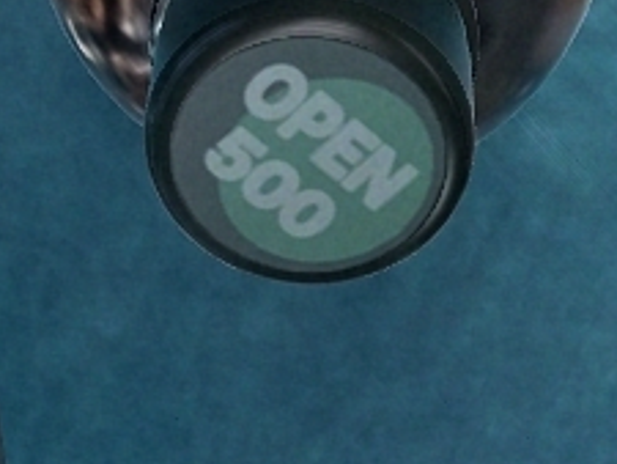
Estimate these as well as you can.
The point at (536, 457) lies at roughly 44.2 centimeters from the camera.
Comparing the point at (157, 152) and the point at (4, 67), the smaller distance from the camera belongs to the point at (157, 152).
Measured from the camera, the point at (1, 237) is 41.2 centimeters away.
